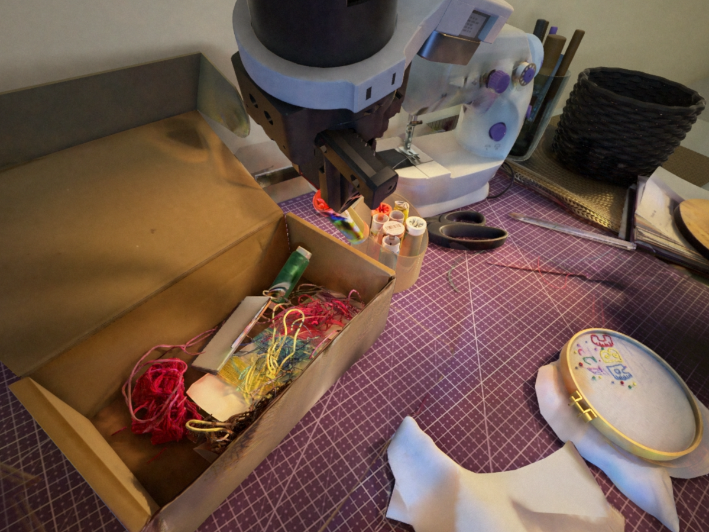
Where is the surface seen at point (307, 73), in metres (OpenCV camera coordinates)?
(-0.015, -0.060, 0.121)

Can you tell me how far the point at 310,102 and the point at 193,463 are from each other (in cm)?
22.3

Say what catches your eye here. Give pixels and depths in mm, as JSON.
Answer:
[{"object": "dark woven basket", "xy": [621, 129], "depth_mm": 490}, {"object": "embroidery hoop", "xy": [613, 393], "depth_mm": 276}]

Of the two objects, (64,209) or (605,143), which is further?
(605,143)

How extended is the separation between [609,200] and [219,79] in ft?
1.631

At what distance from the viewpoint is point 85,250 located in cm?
24.3

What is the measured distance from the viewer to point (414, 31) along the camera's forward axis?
130mm

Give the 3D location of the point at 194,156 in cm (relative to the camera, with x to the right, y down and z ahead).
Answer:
(-12.7, -8.7, 30.8)

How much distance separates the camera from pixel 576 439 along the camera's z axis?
0.851ft

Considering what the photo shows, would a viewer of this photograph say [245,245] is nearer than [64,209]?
No

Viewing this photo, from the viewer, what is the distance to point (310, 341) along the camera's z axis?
0.887 feet

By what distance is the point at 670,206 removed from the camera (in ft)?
1.553

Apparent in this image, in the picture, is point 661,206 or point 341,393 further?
point 661,206

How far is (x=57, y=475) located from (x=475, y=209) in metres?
0.447

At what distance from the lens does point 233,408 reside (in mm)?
239

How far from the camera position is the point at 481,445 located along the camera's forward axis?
26.0 centimetres

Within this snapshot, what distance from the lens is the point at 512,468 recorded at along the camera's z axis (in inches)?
9.85

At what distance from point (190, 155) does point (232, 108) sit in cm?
5.1
